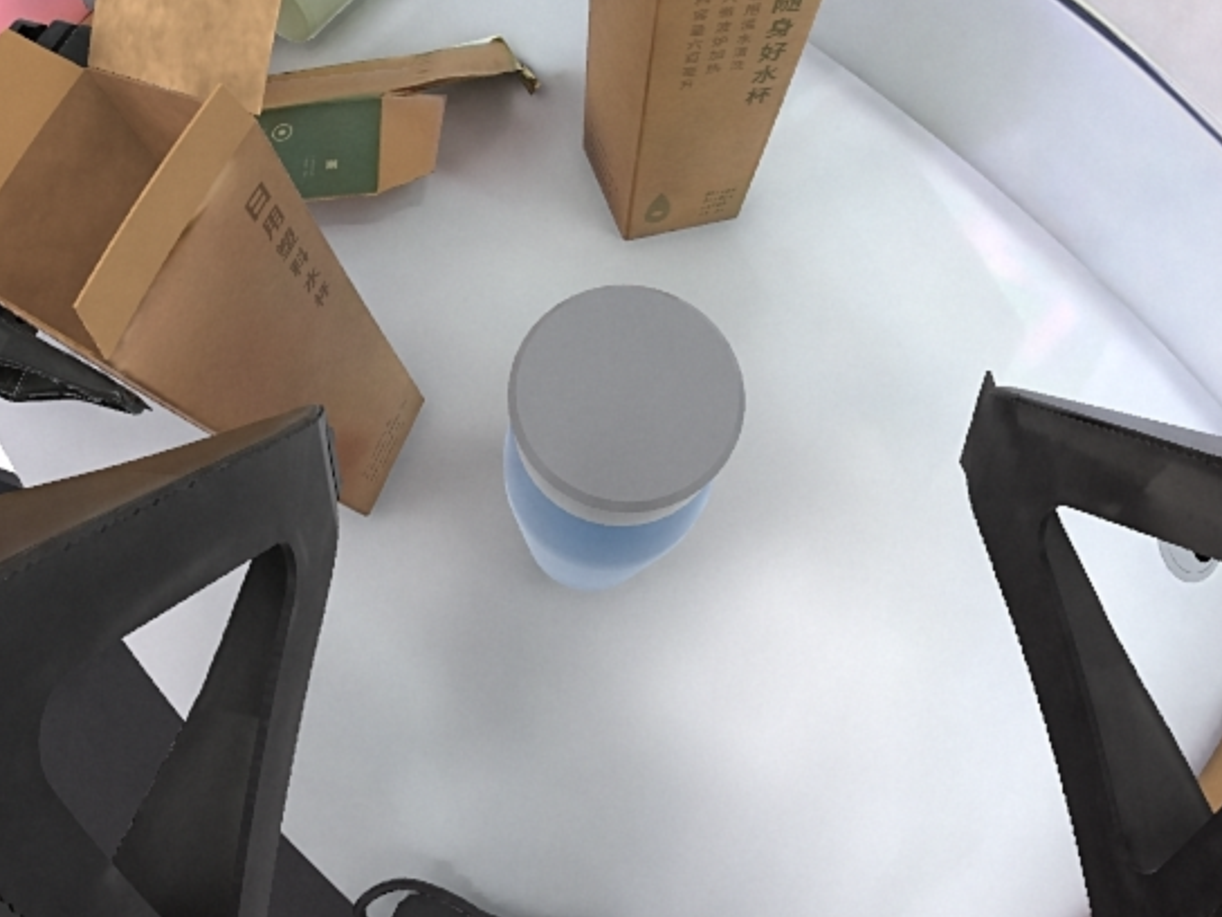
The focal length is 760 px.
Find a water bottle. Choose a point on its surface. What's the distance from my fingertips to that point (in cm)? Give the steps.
Where the fingertips would meet: at (673, 444), depth: about 8.9 cm
Water bottle: at (643, 358), depth: about 13.9 cm
Forward = object depth - fingertip depth = 13.9 - 8.9 = 5.0 cm
Right of the fingertips: about 0.1 cm
Down from the fingertips: about -1.0 cm
Total distance = sqrt(forward^2 + right^2 + down^2) = sqrt(5.0^2 + 0.1^2 + (-1.0)^2) = 5.1 cm
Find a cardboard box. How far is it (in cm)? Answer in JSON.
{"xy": [396, 138], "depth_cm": 34.9}
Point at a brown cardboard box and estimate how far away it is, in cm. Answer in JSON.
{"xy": [88, 216], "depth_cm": 17.5}
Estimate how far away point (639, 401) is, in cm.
13.6
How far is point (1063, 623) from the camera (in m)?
0.07
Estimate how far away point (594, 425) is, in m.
0.14
